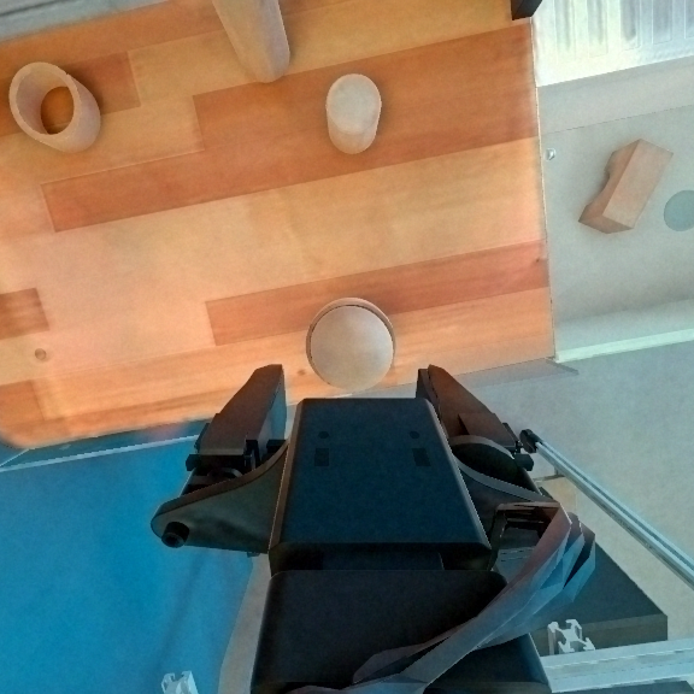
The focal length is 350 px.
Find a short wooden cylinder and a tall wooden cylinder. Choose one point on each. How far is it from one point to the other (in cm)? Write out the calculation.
Short wooden cylinder: at (350, 99), depth ≈ 17.9 cm
Tall wooden cylinder: at (271, 56), depth ≈ 18.3 cm
Offset across the image ≈ 4.9 cm
Depth offset = 18.3 - 17.9 = 0.4 cm
Total distance = √(offset across the image² + depth offset²) = √(4.9² + 0.4²) = 4.9 cm
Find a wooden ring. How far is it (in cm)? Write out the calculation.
Location: (22, 100)
Opposite edges: (34, 138), (74, 78)
Span in the image = √((74 - 34)² + (138 - 78)²) = 72 px
Actual span ≈ 4.1 cm
Distance from the camera = focal length · actual span / span in the image = 350 · 4.1 / 72 = 19.9 cm
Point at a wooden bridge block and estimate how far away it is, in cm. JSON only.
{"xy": [633, 189], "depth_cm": 27.0}
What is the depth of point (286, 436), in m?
0.824
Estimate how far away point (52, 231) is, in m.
0.222
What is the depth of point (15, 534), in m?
0.311
